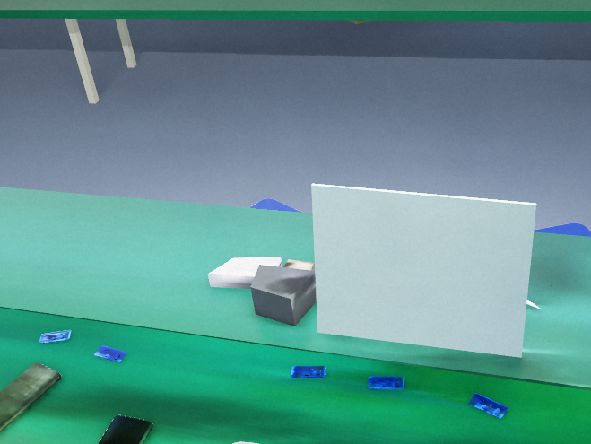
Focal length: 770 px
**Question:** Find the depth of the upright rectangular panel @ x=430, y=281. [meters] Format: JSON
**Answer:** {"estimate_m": 1.38}

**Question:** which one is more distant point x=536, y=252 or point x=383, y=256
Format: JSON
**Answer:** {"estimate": "point x=536, y=252"}

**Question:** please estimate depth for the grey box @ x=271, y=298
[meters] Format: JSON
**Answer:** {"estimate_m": 1.57}

